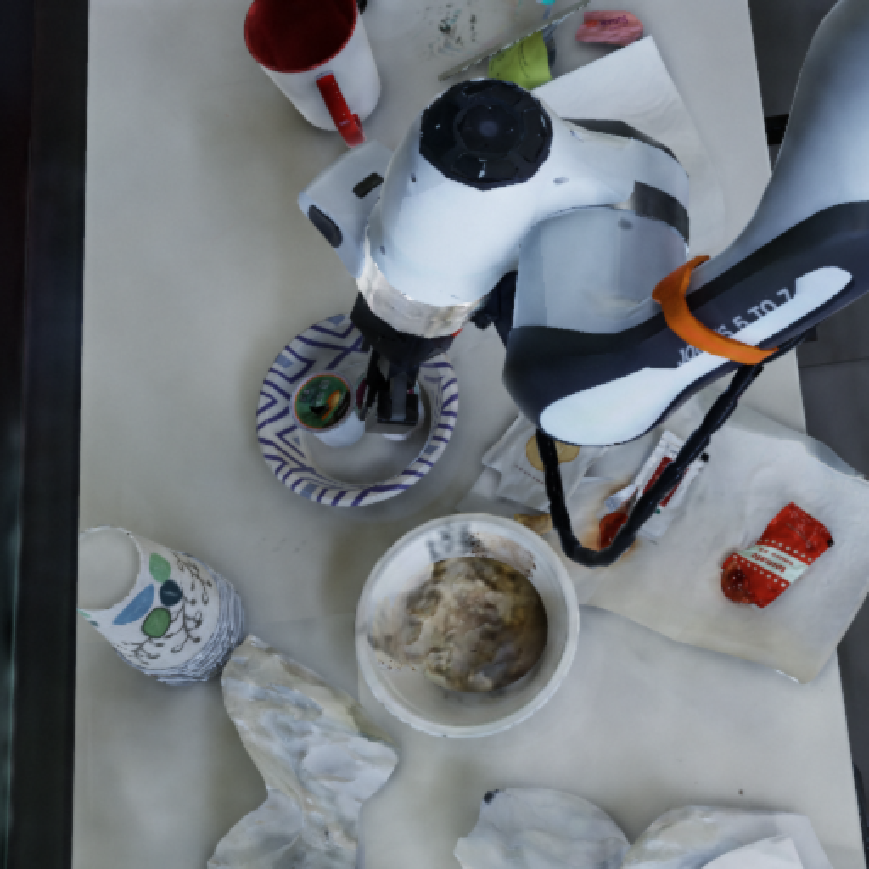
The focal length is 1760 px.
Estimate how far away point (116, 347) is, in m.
1.391
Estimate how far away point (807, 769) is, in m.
1.156
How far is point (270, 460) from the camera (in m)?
1.282
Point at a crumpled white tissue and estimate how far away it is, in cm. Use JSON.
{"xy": [336, 749], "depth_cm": 121.6}
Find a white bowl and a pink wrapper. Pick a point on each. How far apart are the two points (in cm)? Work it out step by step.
White bowl: pixel (560, 603), depth ≈ 118.6 cm
Pink wrapper: pixel (616, 24), depth ≈ 137.2 cm
Offset across the image ≈ 43.6 cm
Depth offset = 137.2 - 118.6 = 18.6 cm
Distance = √(offset across the image² + depth offset²) = √(43.6² + 18.6²) = 47.4 cm
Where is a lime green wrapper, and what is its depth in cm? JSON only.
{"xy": [537, 61], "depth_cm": 136.0}
